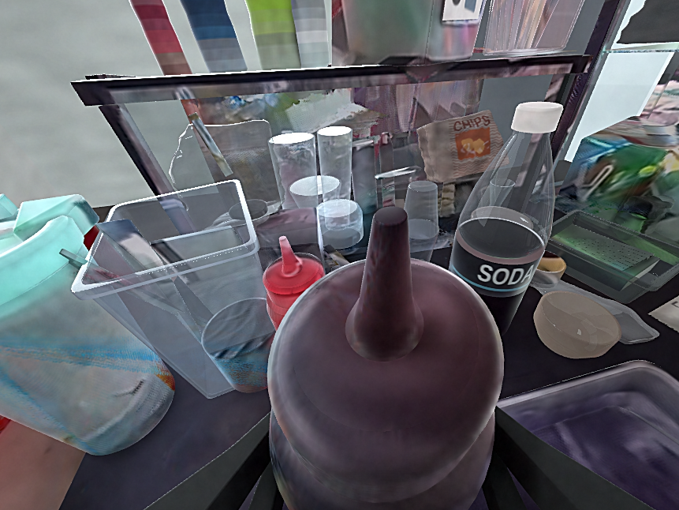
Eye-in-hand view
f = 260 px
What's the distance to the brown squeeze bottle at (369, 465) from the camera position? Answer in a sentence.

By my estimate, the brown squeeze bottle at (369, 465) is 1.6 inches from the camera.

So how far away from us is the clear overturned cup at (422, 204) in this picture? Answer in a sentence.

Looking through the camera, the clear overturned cup at (422, 204) is about 14.5 inches away.

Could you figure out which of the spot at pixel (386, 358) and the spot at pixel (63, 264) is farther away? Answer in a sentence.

Of the spot at pixel (386, 358) and the spot at pixel (63, 264), the camera is farther from the spot at pixel (63, 264).

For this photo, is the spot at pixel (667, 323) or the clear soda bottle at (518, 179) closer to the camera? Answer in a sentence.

Looking at the spot at pixel (667, 323) and the clear soda bottle at (518, 179), the camera sits closer to the clear soda bottle at (518, 179).

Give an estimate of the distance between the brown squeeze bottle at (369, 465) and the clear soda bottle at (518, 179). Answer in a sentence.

The estimated distance from the clear soda bottle at (518, 179) to the brown squeeze bottle at (369, 465) is 9.8 inches.

